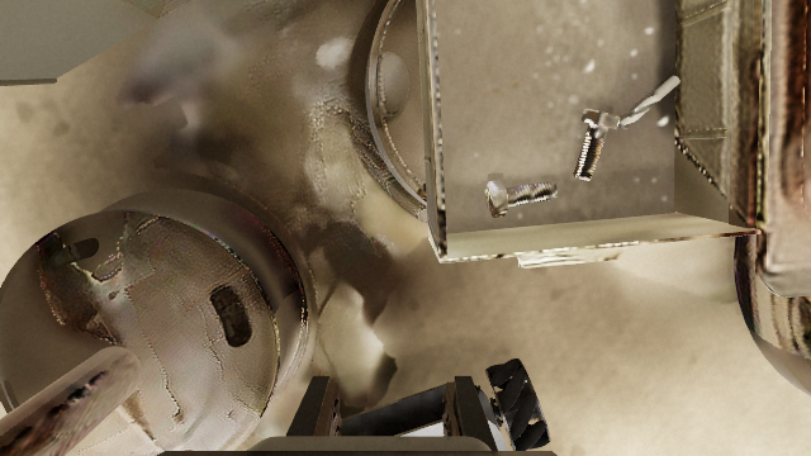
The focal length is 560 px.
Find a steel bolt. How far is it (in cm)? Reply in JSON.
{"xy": [513, 196], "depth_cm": 27.4}
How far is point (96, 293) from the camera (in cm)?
93.0
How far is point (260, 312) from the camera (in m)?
1.008
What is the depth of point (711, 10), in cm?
24.4
